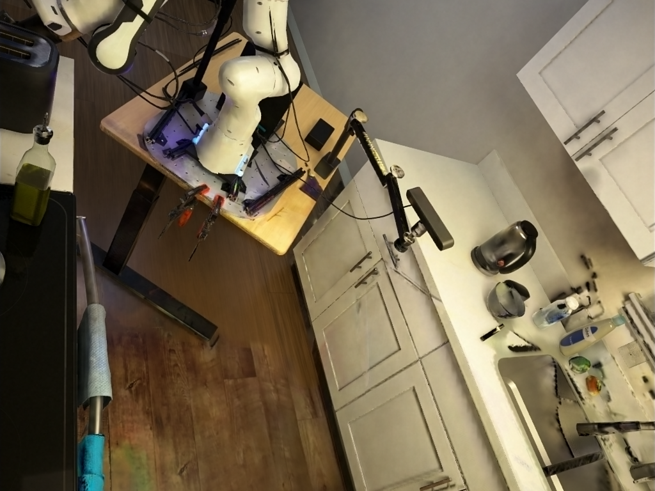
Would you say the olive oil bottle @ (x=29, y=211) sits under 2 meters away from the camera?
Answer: yes
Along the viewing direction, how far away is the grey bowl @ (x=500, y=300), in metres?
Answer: approximately 1.79 meters
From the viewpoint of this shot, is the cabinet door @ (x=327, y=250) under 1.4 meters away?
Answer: no
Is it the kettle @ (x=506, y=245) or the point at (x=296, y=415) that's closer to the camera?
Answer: the kettle @ (x=506, y=245)
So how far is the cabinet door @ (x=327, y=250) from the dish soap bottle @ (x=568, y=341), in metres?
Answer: approximately 1.06 meters
